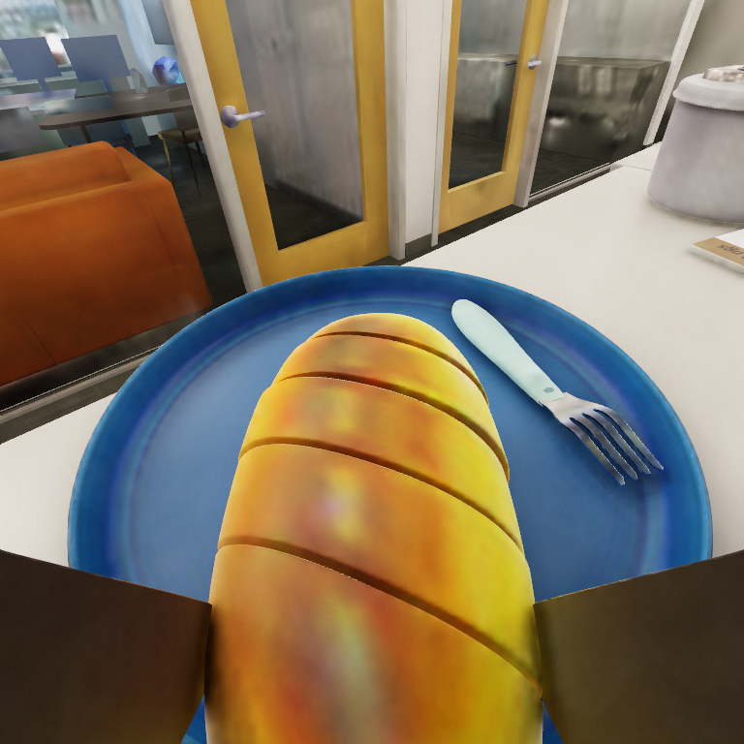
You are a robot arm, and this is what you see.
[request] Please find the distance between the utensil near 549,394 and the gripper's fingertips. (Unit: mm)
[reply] 141 millimeters
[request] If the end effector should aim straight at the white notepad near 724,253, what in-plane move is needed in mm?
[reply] right: 255 millimeters, up: 110 millimeters
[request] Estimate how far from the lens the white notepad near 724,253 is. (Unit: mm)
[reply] 296 millimeters
